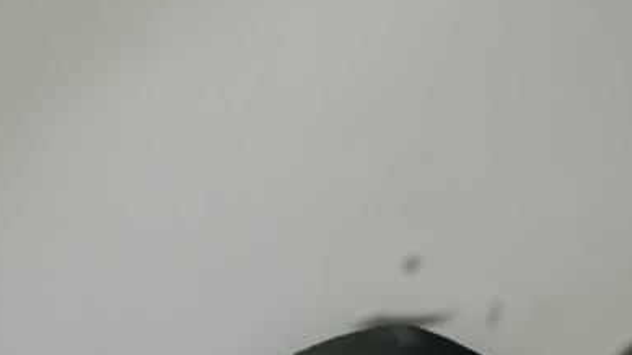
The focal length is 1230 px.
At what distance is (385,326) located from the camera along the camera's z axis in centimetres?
16.9

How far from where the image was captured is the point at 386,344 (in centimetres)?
16.7

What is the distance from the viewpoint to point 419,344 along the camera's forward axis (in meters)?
0.166

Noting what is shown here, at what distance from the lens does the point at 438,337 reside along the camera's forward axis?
16.6cm

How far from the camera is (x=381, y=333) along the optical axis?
16.9cm
